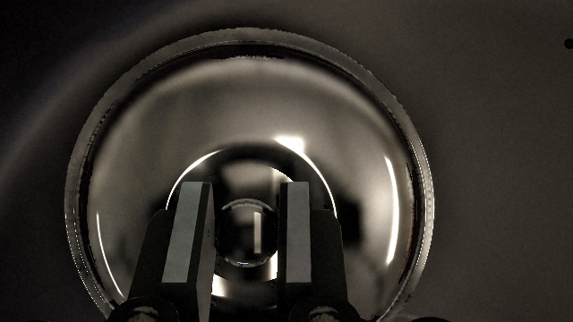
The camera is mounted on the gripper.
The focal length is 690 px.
The spot at pixel <321, 212> or the spot at pixel <228, 26>: which one is nearer the camera? -> The spot at pixel <321, 212>
In three-dimensional space, how far apart are the spot at pixel <410, 126> and the spot at pixel <321, 212>? I need it in metres. -> 0.034 m
Verify: the spot at pixel <410, 126> has smaller depth from the camera than the spot at pixel <481, 271>. -> Yes
distance the spot at pixel <141, 226> and the spot at pixel <49, 116>
I need it in metres. -> 0.045 m
How far is the spot at pixel <141, 226> from me, looking through this camera? I need it in metres. -> 0.164 m
How far does the spot at pixel <101, 146> lie from the point of view of this shot? I need it in metres. -> 0.163 m
